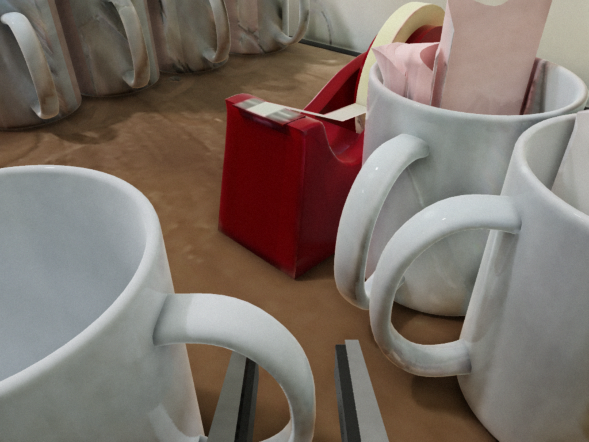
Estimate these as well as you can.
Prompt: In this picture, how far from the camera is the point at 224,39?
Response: 17.1 in

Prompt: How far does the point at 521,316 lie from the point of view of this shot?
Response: 5.6 in

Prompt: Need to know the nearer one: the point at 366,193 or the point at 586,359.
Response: the point at 586,359

